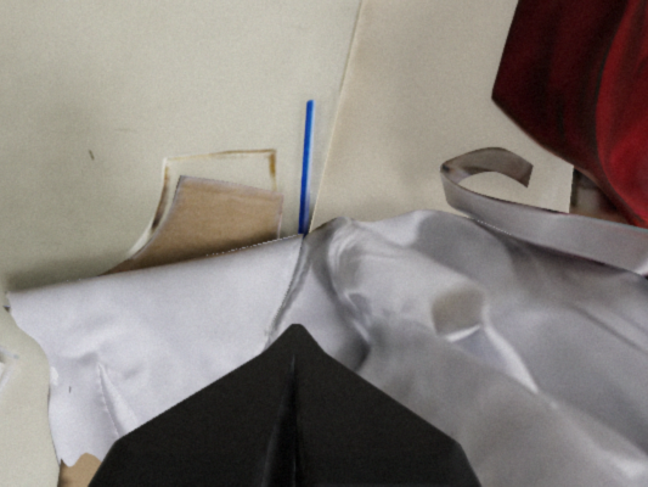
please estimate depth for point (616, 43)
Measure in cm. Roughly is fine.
16
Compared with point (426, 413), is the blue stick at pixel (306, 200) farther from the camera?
yep
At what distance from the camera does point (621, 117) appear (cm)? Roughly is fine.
13
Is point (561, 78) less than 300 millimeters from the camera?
yep
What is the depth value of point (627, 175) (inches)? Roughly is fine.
5
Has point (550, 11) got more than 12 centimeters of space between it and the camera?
yep
